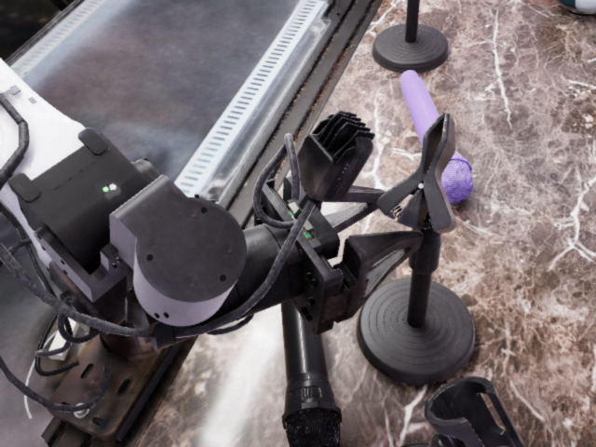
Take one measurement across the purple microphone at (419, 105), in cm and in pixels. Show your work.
Real size ≈ 3.2 cm
Edge pixels: (408, 110), (432, 101)
Apparent size = √((432 - 408)² + (110 - 101)²) = 26 px
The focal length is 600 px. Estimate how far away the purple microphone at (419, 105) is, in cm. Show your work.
Distance = focal length × real size / apparent size = 600 × 3.2 / 26 = 73.8 cm
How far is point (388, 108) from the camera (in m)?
0.802
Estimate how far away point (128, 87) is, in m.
0.876
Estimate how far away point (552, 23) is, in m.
0.902
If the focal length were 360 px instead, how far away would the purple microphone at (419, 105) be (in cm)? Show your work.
Distance = focal length × real size / apparent size = 360 × 3.2 / 26 = 44.3 cm
